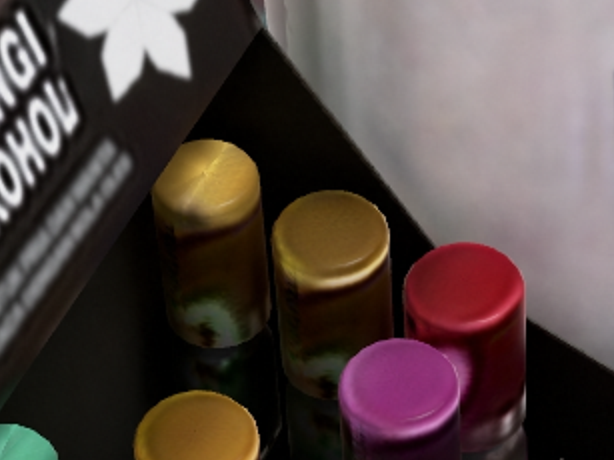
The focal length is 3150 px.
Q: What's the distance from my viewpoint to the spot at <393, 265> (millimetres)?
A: 467 millimeters.
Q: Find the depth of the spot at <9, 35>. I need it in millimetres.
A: 393 millimeters.
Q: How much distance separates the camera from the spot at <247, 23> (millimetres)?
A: 438 millimeters.
